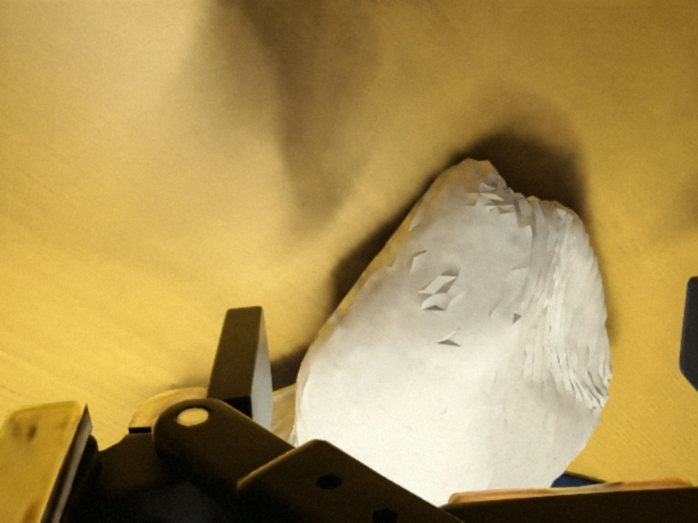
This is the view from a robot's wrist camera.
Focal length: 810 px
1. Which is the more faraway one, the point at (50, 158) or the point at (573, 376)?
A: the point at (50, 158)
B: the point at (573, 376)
B: the point at (573, 376)
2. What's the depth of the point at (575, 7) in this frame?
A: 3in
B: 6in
B: 6in
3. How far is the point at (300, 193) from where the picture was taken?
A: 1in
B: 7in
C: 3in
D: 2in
B: 7in
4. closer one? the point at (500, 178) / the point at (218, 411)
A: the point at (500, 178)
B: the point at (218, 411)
B: the point at (218, 411)
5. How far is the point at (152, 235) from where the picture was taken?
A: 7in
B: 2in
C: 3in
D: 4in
A: 7in
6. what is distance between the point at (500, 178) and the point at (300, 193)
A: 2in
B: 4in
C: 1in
A: 2in
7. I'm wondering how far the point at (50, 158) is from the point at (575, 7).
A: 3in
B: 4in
B: 4in
